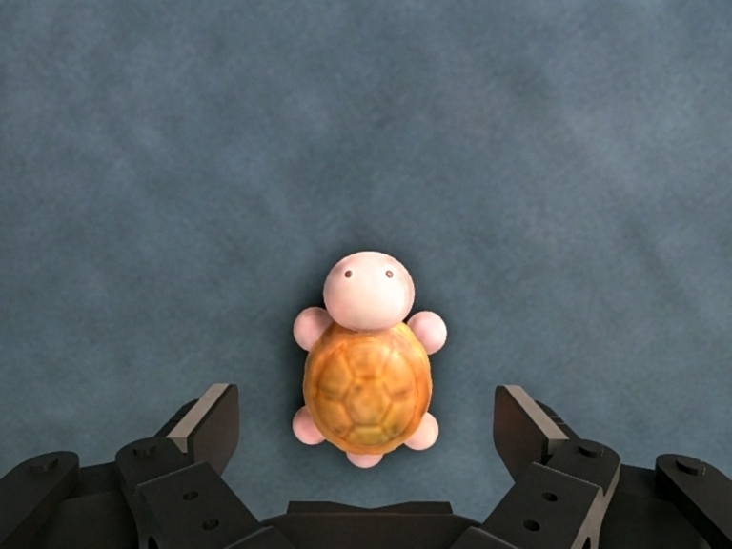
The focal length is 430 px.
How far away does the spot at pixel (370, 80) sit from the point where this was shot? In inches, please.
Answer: Somewhere near 6.2 in.
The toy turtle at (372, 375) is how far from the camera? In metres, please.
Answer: The toy turtle at (372, 375) sits about 0.146 m away.
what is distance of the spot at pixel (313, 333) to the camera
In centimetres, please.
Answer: I'd estimate 15.9 cm.
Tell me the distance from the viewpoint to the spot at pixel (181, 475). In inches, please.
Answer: About 3.1 in.
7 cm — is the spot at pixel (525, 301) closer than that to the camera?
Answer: No
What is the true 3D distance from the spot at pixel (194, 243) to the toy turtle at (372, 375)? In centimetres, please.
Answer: Looks like 8.6 cm.
